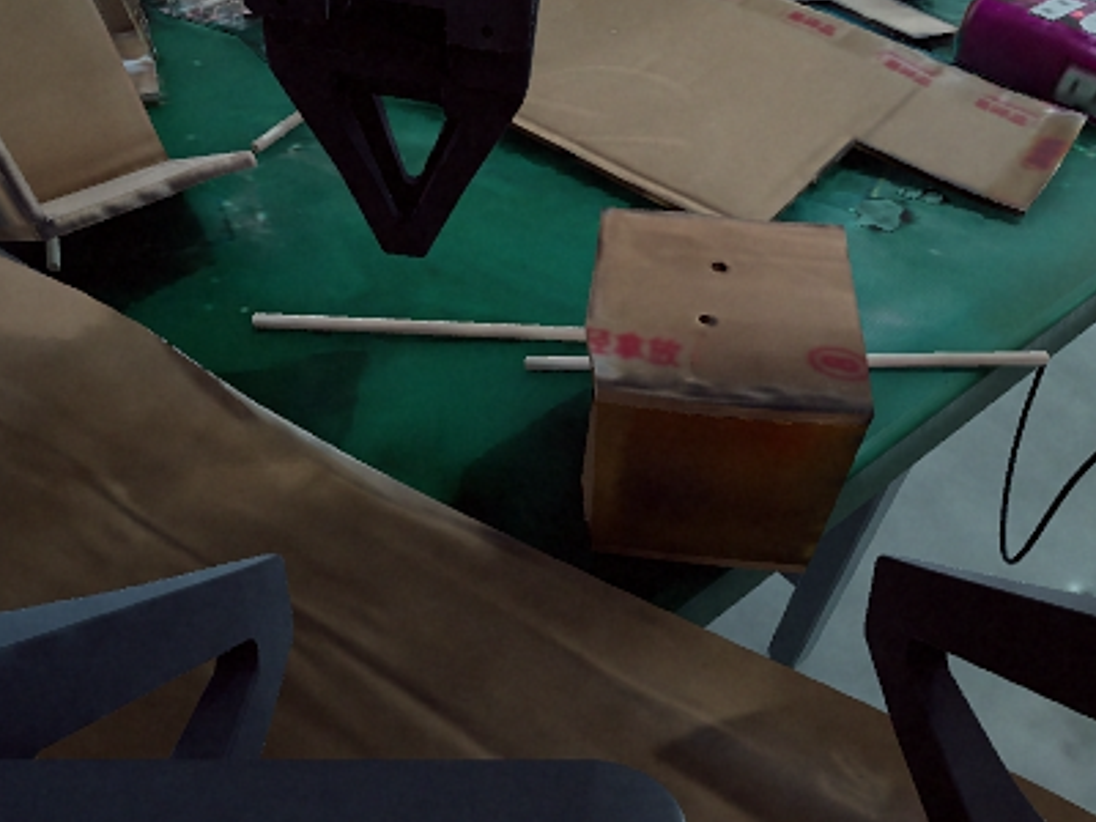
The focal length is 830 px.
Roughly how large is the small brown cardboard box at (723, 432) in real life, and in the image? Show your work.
Physical span: about 10.1 cm
Edge pixels: (712, 564), (742, 219)
Span in the image = sqrt((742 - 712)^2 + (564 - 219)^2) = 346 px
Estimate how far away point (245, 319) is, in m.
0.322
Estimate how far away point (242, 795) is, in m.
0.045
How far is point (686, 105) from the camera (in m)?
0.413
